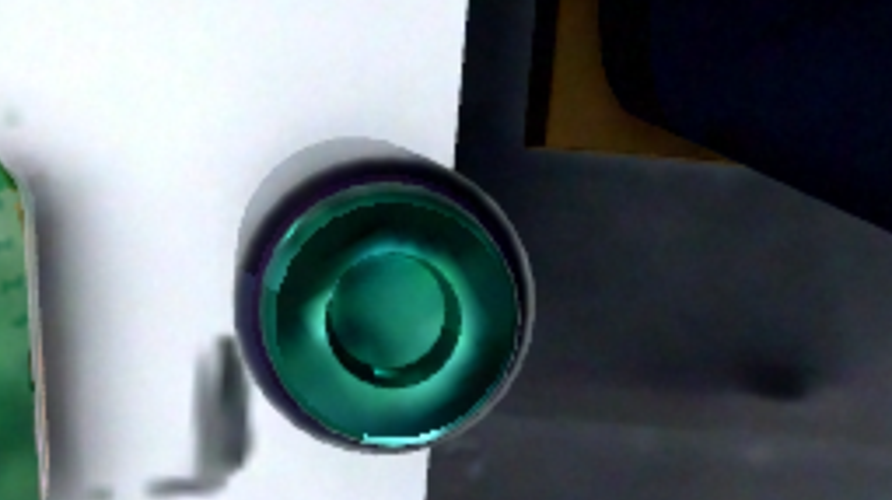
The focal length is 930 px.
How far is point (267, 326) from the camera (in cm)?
15.6
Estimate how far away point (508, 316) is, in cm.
15.5
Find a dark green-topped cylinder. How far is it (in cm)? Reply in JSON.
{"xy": [376, 354], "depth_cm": 16.5}
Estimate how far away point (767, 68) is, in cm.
70.2
